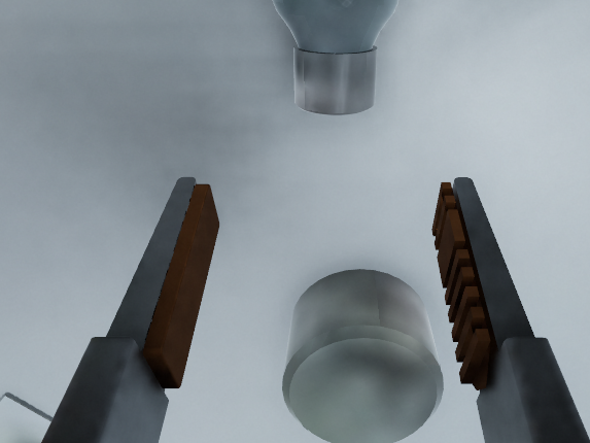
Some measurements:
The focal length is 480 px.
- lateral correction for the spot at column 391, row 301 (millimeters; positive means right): +23
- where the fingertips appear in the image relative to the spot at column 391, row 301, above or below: above
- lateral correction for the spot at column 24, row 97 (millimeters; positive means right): -112
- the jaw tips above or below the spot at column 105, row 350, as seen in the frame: above
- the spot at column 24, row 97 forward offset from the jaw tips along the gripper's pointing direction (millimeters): 71
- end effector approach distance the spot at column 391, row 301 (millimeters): 25
